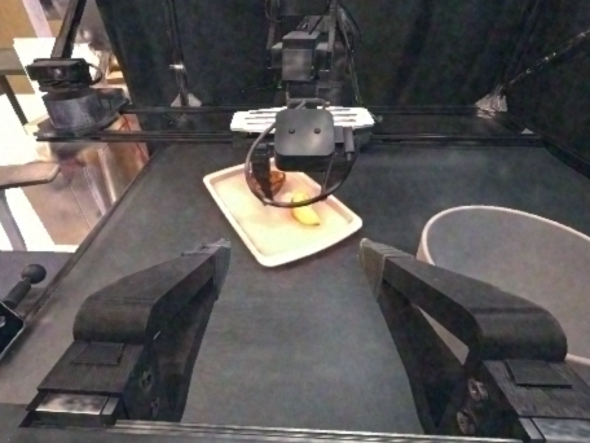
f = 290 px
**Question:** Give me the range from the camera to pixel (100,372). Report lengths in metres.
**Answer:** 0.066

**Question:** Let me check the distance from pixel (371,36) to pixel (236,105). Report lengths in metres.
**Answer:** 0.360

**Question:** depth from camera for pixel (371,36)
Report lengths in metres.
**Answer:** 0.673

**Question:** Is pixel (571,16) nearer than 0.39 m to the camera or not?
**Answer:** no

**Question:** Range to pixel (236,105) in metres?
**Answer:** 0.696

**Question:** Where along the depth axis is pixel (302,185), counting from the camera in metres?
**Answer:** 0.457

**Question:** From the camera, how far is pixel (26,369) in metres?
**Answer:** 0.233

